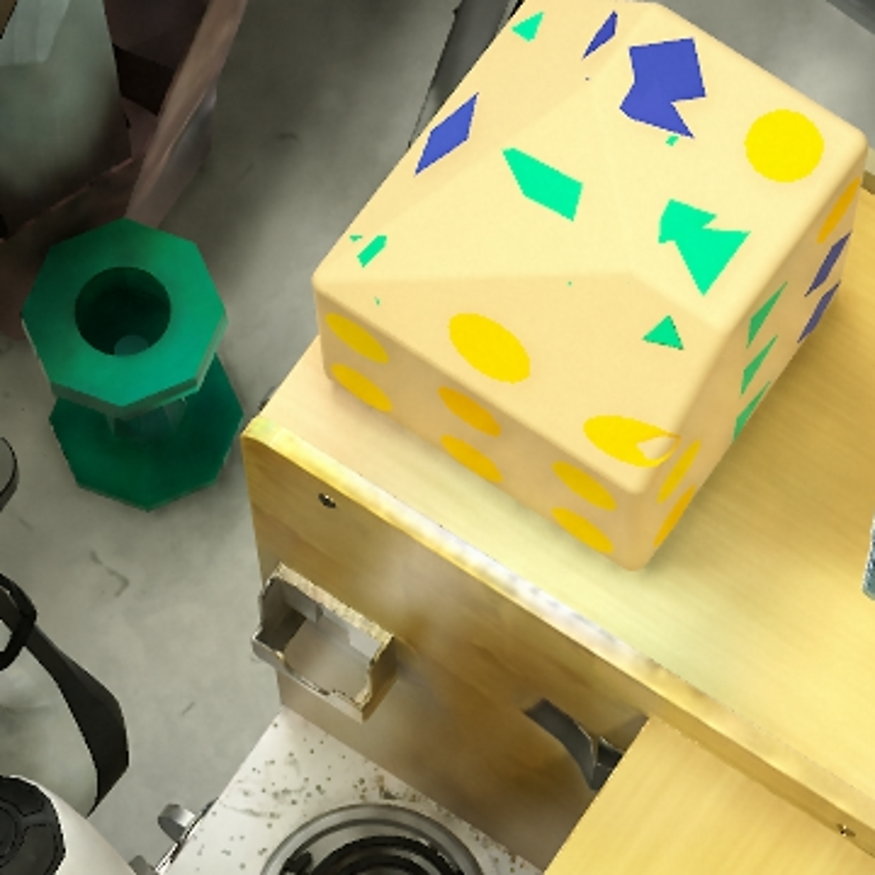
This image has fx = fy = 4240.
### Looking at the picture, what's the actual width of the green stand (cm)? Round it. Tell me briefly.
Looks like 12 cm.

